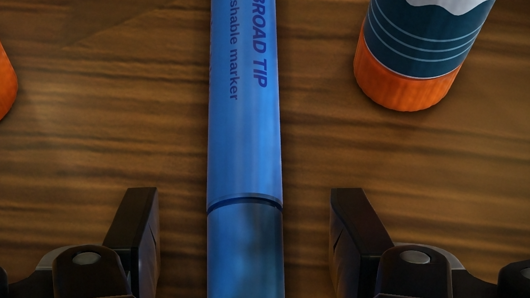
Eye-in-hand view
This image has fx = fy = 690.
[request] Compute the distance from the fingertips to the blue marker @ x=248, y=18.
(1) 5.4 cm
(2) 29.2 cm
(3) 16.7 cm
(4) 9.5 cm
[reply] 1
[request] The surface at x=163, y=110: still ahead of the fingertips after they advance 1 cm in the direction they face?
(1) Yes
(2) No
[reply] 1
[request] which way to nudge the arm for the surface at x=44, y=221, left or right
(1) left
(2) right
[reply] 1
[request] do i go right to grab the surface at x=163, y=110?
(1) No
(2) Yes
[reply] 1
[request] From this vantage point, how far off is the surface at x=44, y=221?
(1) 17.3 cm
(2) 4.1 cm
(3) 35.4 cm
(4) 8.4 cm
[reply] 1
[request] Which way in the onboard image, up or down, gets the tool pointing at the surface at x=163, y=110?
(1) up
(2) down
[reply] 1
